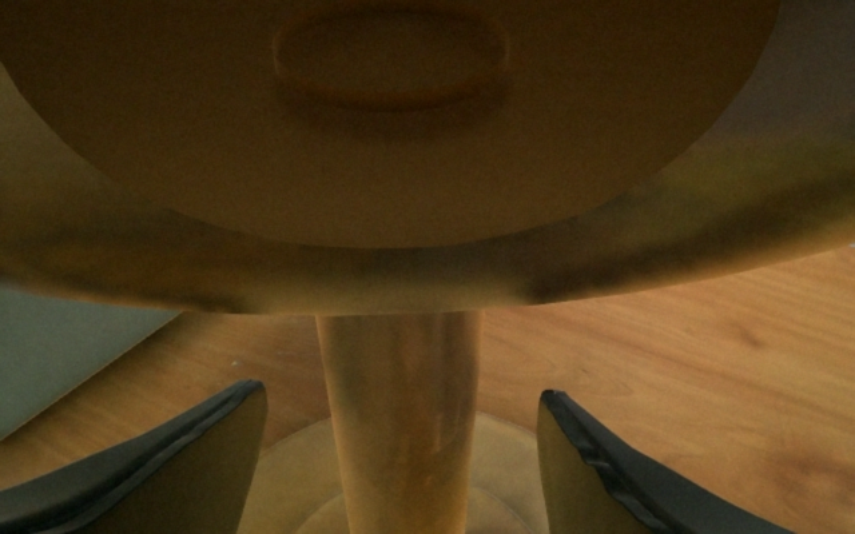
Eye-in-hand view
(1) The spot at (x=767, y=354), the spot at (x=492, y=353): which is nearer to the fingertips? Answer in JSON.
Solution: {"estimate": "spot at (x=492, y=353)"}
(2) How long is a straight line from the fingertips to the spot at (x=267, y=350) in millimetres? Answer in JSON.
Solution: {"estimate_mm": 159}
